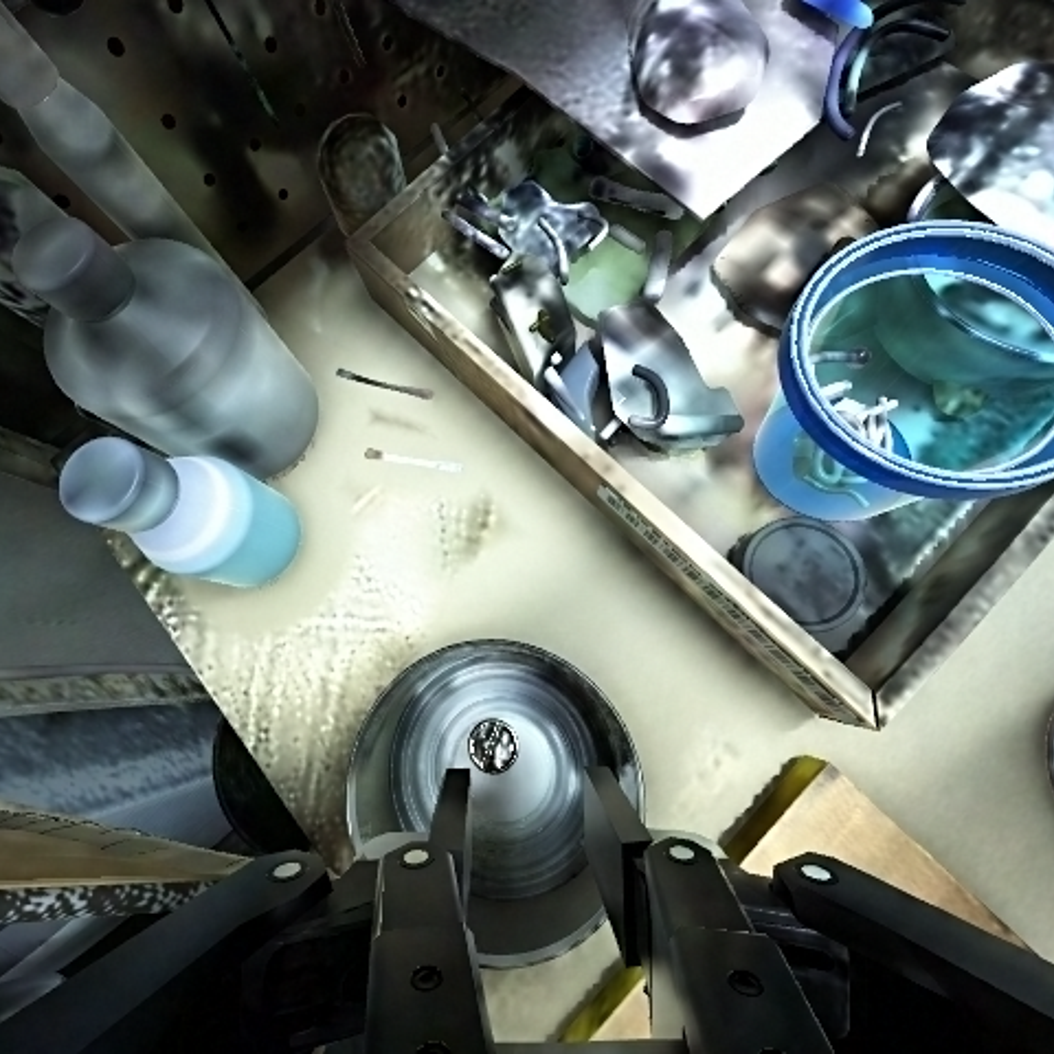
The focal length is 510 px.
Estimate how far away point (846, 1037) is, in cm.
7.2
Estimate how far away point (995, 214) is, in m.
0.162
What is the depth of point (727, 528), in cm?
18.6
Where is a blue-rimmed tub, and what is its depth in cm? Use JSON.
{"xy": [1037, 385], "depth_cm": 14.0}
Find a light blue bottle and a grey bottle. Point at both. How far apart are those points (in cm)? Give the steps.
Light blue bottle: pixel (258, 519), depth ~ 17.4 cm
Grey bottle: pixel (233, 380), depth ~ 16.2 cm
Gap across the image ~ 4.3 cm
Depth gap = 17.4 - 16.2 = 1.2 cm
Total distance = sqrt(gap across the image**2 + depth gap**2) = sqrt(4.3**2 + 1.2**2) = 4.5 cm
